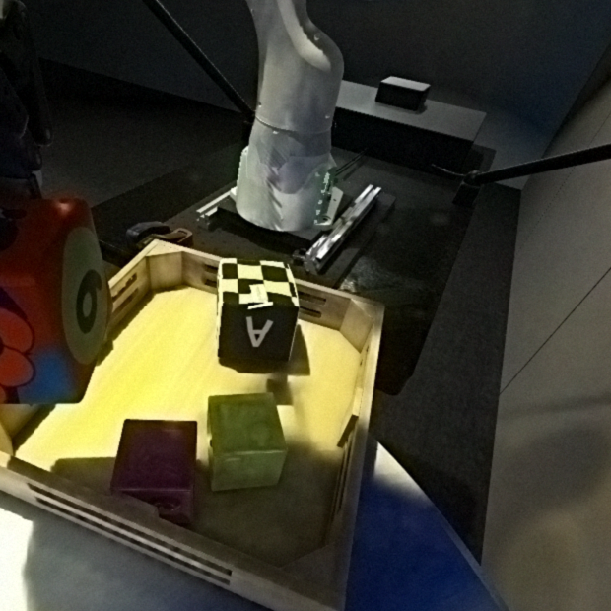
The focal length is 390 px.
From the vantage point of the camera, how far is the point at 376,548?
0.29 metres

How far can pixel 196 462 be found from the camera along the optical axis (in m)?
0.30

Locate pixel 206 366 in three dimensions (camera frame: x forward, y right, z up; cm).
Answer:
(38.5, -11.3, -6.5)

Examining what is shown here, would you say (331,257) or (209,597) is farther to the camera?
(331,257)

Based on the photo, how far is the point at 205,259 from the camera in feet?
1.48

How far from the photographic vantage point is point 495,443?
1.77 metres

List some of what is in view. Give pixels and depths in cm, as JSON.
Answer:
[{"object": "magenta cube", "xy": [163, 475], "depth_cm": 23.9}, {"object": "light green cube", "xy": [236, 426], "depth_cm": 28.1}]

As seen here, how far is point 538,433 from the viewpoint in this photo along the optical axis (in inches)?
57.61

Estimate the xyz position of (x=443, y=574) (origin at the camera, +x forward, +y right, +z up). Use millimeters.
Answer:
(291, 91, -197)

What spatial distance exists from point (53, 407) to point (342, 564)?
0.875 feet

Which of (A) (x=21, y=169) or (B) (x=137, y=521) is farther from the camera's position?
(B) (x=137, y=521)

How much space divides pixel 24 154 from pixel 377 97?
1177 mm

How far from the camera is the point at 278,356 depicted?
0.40m

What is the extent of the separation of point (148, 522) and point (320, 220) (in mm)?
518

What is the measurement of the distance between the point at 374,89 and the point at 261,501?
4.420ft

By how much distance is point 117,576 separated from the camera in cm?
23.0

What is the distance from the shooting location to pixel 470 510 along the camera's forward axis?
1508 millimetres
